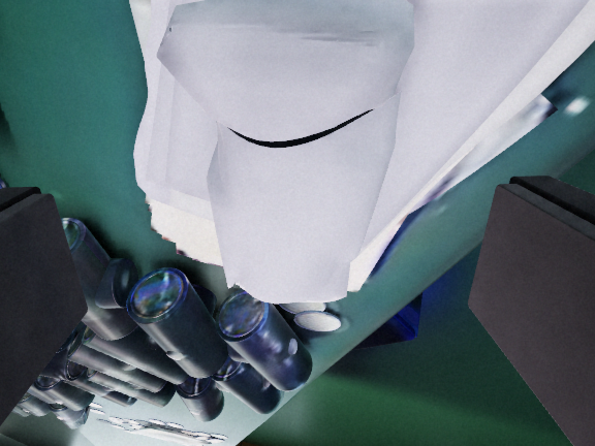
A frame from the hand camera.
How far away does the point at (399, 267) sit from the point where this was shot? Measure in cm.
about 24.8 cm
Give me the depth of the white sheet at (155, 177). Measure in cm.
about 20.0 cm
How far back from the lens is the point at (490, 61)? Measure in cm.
about 13.2 cm
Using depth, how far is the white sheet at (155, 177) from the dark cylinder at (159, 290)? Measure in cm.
about 9.9 cm
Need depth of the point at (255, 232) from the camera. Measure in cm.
about 12.7 cm
